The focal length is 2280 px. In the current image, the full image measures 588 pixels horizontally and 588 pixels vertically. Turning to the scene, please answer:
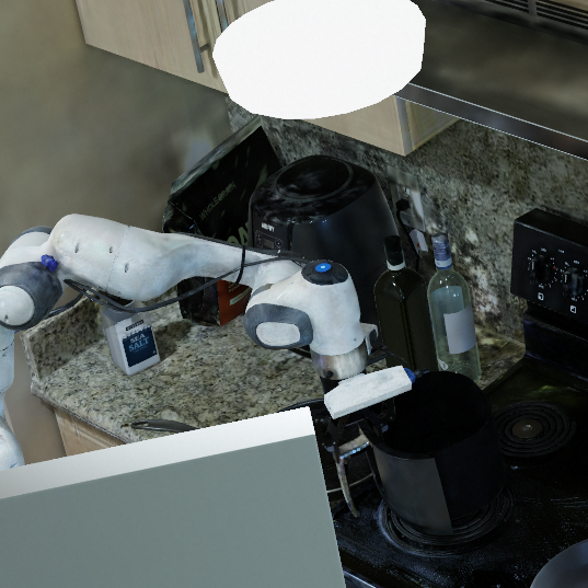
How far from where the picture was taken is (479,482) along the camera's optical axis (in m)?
3.641

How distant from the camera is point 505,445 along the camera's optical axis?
388.6 centimetres

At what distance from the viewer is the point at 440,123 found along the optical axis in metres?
3.739

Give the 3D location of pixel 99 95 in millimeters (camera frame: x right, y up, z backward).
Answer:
(-367, 373, -4294)

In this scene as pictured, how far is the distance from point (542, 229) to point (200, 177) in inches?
29.21

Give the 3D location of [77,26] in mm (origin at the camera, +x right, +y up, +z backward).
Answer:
(-399, 492, -4205)

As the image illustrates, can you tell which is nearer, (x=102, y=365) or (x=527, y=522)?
(x=527, y=522)

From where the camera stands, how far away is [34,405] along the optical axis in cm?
441.8

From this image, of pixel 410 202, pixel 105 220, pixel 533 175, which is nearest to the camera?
pixel 105 220

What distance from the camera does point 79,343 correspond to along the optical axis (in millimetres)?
4424

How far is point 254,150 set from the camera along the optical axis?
14.510ft

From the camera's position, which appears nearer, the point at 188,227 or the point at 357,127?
the point at 357,127

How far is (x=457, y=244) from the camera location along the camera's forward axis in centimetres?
422.3

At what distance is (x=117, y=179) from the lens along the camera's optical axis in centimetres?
439.2

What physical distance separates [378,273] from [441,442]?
0.501 metres

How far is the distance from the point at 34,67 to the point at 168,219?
1.298 feet

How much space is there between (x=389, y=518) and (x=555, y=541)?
29.3cm
